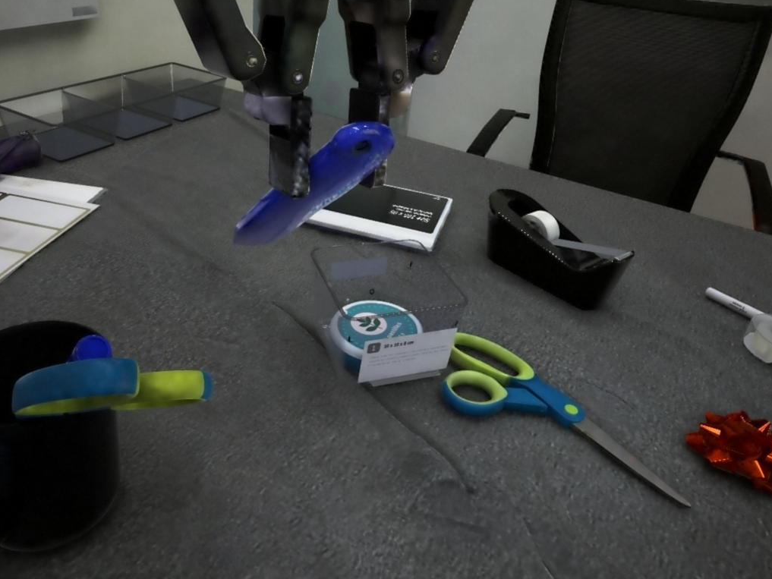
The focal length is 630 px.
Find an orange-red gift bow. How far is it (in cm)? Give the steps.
Pixel: (753, 459)
Edge pixels: (733, 473), (760, 418)
Apparent size = √((760 − 733)² + (473 − 418)²) = 61 px
True size ≈ 4.5 cm
Distance = focal length × true size ÷ apparent size = 630 × 4.5 ÷ 61 = 46.5 cm
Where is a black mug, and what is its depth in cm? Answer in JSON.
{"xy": [45, 469], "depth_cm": 31.4}
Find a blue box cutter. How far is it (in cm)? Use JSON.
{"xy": [331, 174], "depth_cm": 23.8}
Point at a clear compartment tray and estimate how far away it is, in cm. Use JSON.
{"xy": [162, 95], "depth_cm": 90.7}
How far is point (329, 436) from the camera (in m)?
0.44
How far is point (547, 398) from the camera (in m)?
0.48
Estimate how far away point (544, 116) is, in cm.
150.4
